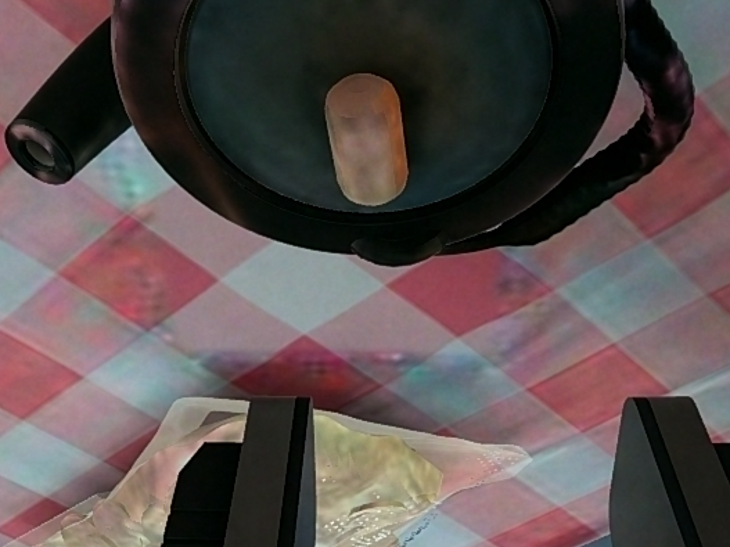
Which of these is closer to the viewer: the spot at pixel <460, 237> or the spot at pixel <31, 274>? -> The spot at pixel <460, 237>
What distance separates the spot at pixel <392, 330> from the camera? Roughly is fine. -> 32 cm
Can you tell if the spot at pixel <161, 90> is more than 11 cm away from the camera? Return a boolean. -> True
